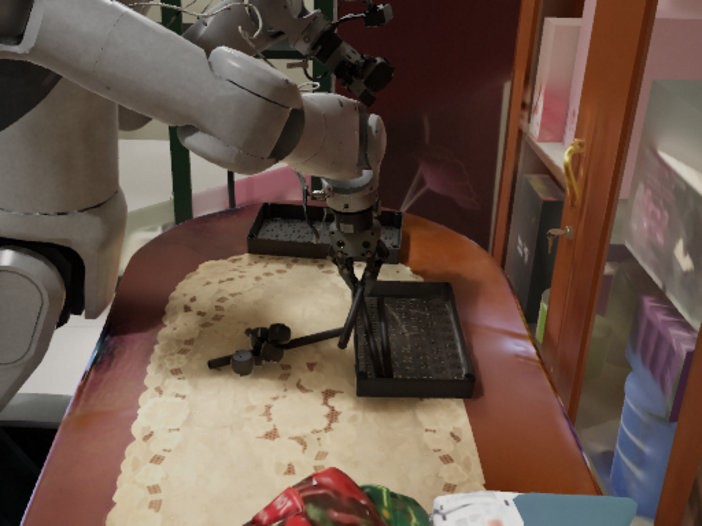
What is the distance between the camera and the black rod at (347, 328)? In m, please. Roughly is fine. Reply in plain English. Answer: From the lens, the black rod at (347, 328) is about 1.20 meters away.
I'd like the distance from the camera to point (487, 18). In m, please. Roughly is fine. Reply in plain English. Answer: As far as I can tell, point (487, 18) is 2.16 meters from the camera.
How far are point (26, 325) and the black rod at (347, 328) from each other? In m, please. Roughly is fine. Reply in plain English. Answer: The black rod at (347, 328) lies at a distance from point (26, 325) of about 0.45 meters.
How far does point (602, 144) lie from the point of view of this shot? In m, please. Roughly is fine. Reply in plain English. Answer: In this image, the depth of point (602, 144) is roughly 1.07 meters.
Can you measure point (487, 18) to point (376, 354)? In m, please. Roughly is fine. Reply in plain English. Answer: The straight-line distance between point (487, 18) and point (376, 354) is 1.24 meters.
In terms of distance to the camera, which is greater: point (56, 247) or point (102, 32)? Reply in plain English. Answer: Between point (56, 247) and point (102, 32), the one lying at greater depth is point (56, 247).
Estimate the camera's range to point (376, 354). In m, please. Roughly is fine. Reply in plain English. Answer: The depth at point (376, 354) is 1.23 meters.
